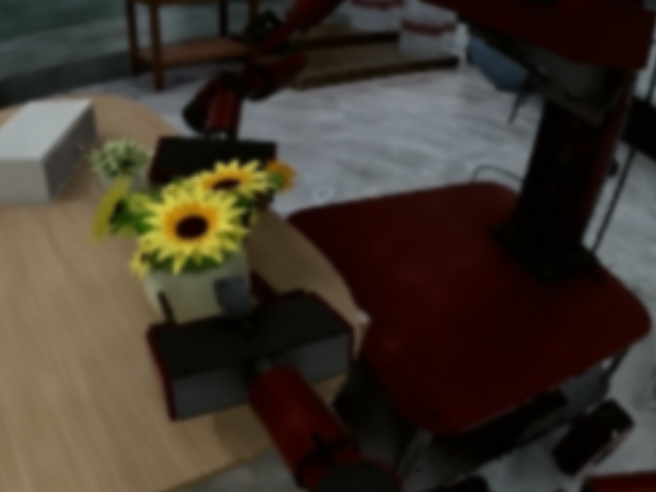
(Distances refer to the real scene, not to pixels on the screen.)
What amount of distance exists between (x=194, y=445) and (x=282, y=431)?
0.147 meters

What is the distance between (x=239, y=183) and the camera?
1.652ft

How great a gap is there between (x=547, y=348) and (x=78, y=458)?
68.5 cm

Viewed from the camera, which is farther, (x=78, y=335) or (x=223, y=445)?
(x=78, y=335)

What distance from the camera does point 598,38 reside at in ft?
1.672

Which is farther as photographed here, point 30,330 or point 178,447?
point 30,330

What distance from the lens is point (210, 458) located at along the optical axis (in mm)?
409

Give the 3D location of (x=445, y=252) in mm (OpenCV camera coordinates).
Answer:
(220, 11, 941)

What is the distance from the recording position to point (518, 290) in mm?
878

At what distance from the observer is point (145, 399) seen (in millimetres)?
447

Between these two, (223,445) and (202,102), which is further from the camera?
(202,102)

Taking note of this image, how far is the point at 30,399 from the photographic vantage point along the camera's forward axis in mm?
418

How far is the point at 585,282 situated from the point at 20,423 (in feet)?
3.126

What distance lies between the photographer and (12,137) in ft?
2.283

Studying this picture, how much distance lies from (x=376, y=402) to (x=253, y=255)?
387mm

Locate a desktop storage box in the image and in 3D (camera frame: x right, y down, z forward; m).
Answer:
[57,129], at (-0.425, -0.193, 0.726)

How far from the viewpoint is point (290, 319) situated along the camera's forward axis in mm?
427

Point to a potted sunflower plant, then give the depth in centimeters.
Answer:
(186,274), 49.4 centimeters

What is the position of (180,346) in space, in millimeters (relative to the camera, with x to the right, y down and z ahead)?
(-114, 79, 386)
